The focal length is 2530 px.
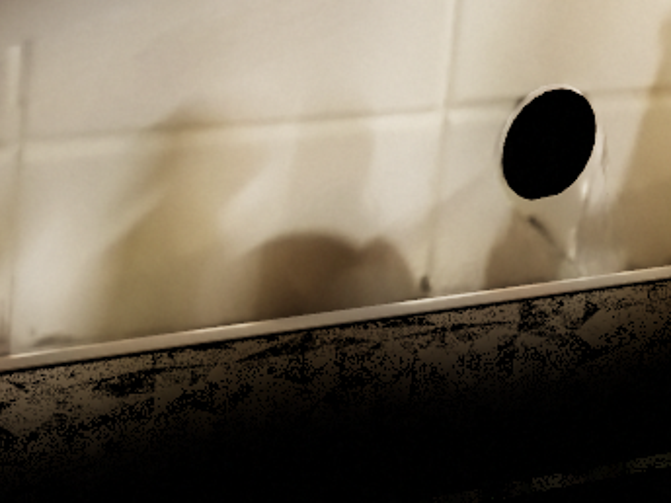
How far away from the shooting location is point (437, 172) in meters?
1.14

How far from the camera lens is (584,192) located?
119.6cm

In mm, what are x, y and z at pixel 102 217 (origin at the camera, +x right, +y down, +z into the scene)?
(-96, -14, 1050)

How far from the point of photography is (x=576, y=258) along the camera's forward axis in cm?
120.7

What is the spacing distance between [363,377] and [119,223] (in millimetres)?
159

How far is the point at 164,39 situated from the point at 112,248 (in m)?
0.09

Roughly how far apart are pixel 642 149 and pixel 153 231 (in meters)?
0.27

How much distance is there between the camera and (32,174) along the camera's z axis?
1025 mm

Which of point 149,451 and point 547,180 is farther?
point 547,180

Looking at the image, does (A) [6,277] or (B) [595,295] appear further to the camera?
(B) [595,295]

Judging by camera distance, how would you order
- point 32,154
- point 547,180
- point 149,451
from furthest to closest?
point 547,180
point 149,451
point 32,154

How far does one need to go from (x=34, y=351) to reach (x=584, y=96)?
0.963ft

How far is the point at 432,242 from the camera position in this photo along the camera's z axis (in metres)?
1.15

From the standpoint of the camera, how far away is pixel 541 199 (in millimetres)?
1182

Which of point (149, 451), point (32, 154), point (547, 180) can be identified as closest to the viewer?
point (32, 154)

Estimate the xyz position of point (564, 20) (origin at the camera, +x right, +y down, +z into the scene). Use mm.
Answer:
(105, -106, 1156)

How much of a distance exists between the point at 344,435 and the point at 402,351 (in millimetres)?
51

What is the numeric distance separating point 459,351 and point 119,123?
0.23 metres

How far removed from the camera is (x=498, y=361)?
1180 millimetres

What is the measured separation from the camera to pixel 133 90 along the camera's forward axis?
1.04 metres

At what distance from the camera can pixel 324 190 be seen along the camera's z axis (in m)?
1.11

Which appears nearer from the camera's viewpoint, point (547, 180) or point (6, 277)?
point (6, 277)

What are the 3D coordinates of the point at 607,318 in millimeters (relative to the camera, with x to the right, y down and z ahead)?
(132, 33, 1231)
